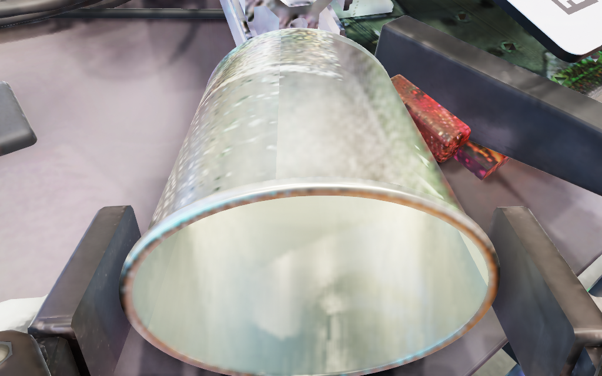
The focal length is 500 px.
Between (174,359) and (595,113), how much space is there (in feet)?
0.422

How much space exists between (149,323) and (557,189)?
0.139 m

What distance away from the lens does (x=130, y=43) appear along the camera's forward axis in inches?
7.85

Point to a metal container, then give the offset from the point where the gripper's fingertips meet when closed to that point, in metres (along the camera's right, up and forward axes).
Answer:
(279, 179), offset (-0.007, 0.006, -0.051)

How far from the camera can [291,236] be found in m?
0.148

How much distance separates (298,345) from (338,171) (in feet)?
0.217

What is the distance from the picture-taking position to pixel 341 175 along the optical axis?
3.05 inches

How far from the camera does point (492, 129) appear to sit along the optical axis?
0.522ft

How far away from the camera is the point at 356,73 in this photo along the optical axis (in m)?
0.111

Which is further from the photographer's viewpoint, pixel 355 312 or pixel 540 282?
pixel 355 312

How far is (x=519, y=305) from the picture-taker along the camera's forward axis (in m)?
0.100

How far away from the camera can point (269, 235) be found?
0.146m

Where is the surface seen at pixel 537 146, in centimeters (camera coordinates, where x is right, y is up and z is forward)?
(7.1, 1.2, 14.9)

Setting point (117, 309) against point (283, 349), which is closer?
point (117, 309)

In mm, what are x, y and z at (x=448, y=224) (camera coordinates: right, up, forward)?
(34, -8, 114)

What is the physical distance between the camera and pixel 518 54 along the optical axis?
0.205 m

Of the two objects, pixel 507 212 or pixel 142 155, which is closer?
pixel 507 212

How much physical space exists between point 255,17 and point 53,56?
0.079 m
